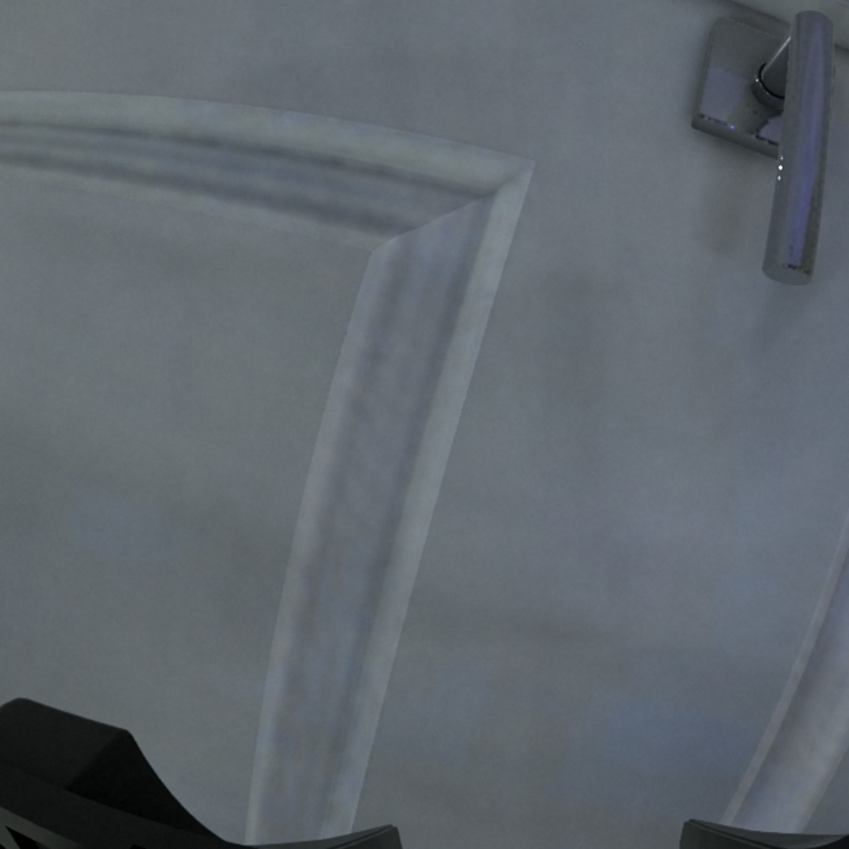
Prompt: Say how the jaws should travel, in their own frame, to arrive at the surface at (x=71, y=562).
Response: 23.9 cm to the left; 1.4 cm up; 11.1 cm forward

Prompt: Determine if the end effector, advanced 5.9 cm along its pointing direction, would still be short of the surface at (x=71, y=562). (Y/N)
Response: Y

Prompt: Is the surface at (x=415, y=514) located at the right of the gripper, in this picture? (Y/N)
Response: N

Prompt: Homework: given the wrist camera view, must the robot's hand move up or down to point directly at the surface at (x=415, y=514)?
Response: up

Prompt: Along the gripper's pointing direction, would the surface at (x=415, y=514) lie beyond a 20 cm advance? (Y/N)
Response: N

